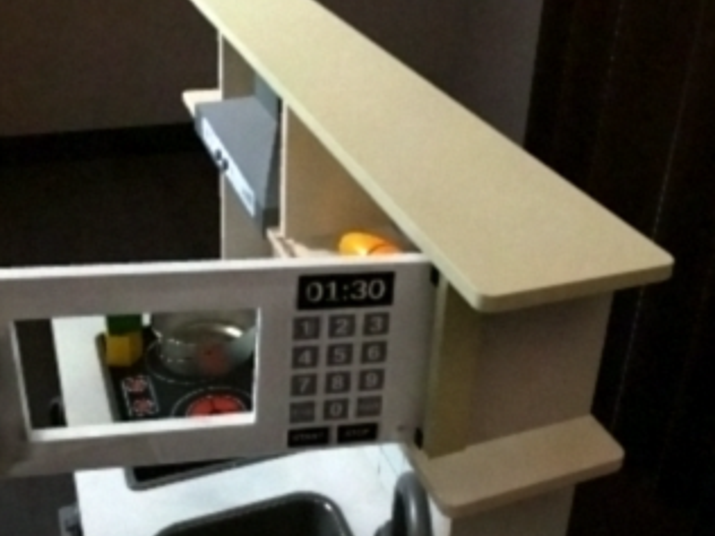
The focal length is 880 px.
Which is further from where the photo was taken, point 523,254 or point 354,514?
point 354,514

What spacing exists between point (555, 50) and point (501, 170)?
1237 millimetres

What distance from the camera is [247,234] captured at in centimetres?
109.8

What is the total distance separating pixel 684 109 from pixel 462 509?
3.593ft

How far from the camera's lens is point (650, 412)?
5.434 ft

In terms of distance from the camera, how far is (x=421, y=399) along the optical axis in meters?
0.519

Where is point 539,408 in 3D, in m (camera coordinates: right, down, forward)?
(0.112, 0.085, 0.542)

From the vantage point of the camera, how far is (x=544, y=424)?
21.70 inches

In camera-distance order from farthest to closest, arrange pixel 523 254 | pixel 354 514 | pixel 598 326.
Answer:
pixel 354 514
pixel 598 326
pixel 523 254

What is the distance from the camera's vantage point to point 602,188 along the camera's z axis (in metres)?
1.621

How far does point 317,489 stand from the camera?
2.866 ft

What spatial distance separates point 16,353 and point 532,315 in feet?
0.900

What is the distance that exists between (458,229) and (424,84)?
258 millimetres

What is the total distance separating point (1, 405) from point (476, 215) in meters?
0.269

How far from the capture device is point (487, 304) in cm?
42.5

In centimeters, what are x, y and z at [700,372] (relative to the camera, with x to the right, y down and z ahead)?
(58.4, 17.6, 148.2)

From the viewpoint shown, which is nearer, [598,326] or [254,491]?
[598,326]

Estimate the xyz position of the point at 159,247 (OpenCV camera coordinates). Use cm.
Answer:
(-52.5, -6.0, 242.1)

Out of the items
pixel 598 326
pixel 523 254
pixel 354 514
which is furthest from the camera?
pixel 354 514

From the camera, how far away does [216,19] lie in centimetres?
85.8

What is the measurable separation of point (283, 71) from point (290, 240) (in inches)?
5.56

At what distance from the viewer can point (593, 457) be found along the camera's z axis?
1.736ft
